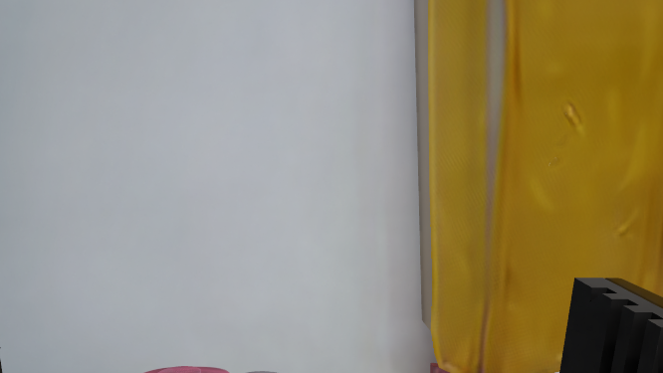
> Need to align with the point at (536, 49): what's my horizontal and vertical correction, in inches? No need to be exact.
8 in right, 3 in up
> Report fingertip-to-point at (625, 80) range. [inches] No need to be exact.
~16 in
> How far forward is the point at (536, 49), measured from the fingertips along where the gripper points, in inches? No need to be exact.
~13 in
